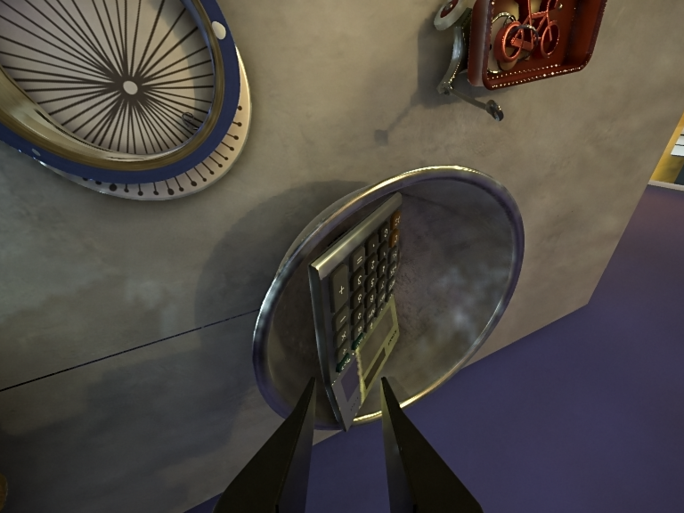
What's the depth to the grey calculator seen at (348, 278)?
Roughly 14.9 centimetres from the viewpoint.
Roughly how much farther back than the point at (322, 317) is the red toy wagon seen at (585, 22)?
Estimated 4.3 centimetres.
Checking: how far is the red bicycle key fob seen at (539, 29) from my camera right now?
It's about 17.1 centimetres away.
